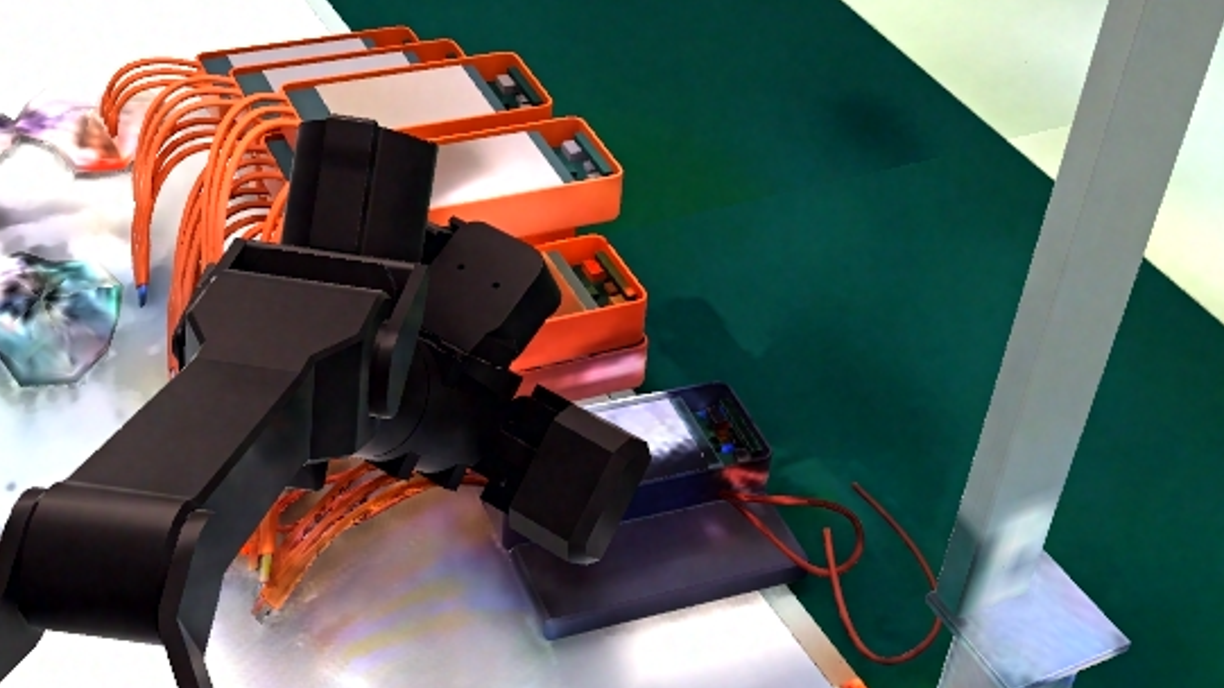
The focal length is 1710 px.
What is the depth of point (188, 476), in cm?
47.1
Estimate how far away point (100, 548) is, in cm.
43.5
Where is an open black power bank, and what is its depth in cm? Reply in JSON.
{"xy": [684, 451], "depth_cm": 89.9}
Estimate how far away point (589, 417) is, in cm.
75.2
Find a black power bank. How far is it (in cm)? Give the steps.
Location: (654, 580)
Edges: (525, 595), (766, 536)
Size in pixels = √((766 − 525)² + (595 − 536)²) = 248 px
True size ≈ 13.0 cm
Depth = focal length × true size ÷ size in pixels = 1710 × 13.0 ÷ 248 = 89.6 cm
